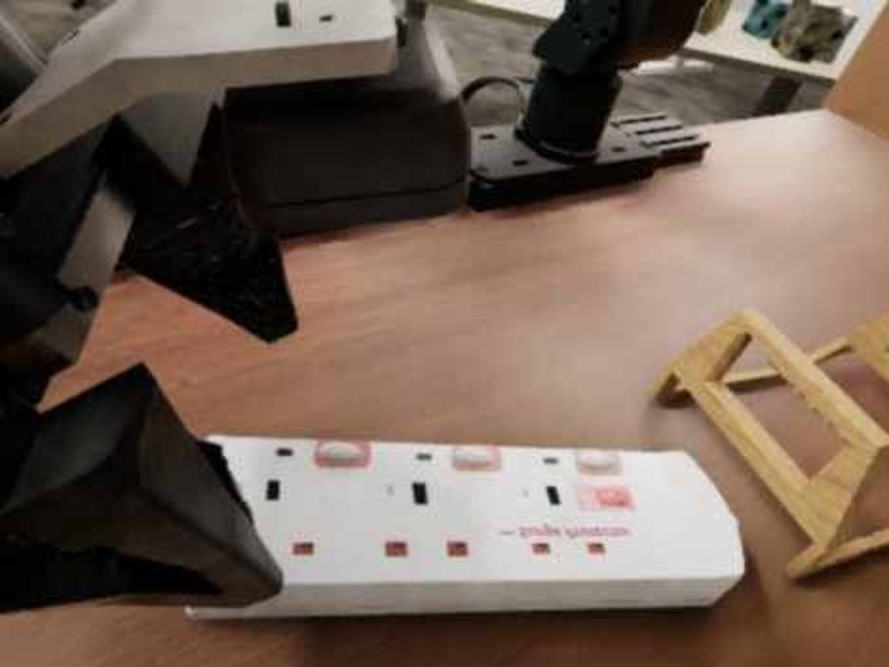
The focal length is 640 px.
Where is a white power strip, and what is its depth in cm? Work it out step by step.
Pixel: (654, 553)
Endpoints: (465, 444), (465, 611)
Size in the image = 611 - 444 = 167 px
Actual size ≈ 6.2 cm
Depth = focal length · actual size / size in the image = 640 · 6.2 / 167 = 23.8 cm
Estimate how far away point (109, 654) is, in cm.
20.4
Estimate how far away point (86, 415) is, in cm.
10.2
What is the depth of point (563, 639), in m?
0.24
